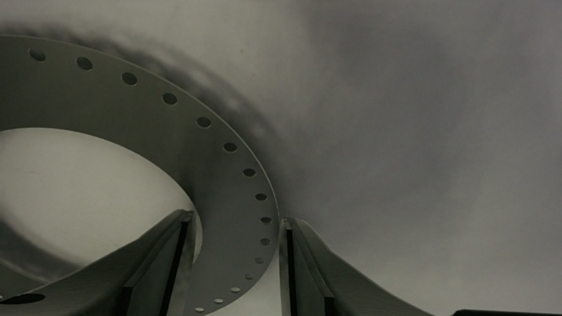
Query: How far do you reckon the metal disc @ (203, 151) is from the surface at (372, 145)? Answer in a sentence.
Result: They're about 5.5 centimeters apart.
Query: At what distance from the camera does the metal disc @ (203, 151) appear? Tell me briefly.
Result: 12.3 centimeters, roughly.
Query: camera to the surface at (372, 145) distance pls
Tell me briefly.
Result: Around 13.6 centimeters.
Query: Estimate the camera's range to the surface at (224, 276). Tell me briefly.
Result: About 16.4 centimeters from the camera.
Query: what depth is the surface at (426, 55) at
Tell me briefly.
Result: 11.5 centimeters.
Query: Length of the straight line joining the surface at (125, 266) and the surface at (426, 55)? Answer in a sentence.
Result: It's about 9.5 centimeters.
Query: what is distance of the surface at (125, 266) to the camera
Answer in a sentence.
Result: The camera is 9.1 centimeters from the surface at (125, 266).
Query: Of the surface at (198, 312) and the surface at (96, 192), which has the smaller depth? Answer in a sentence.
Result: The surface at (96, 192) is closer to the camera.
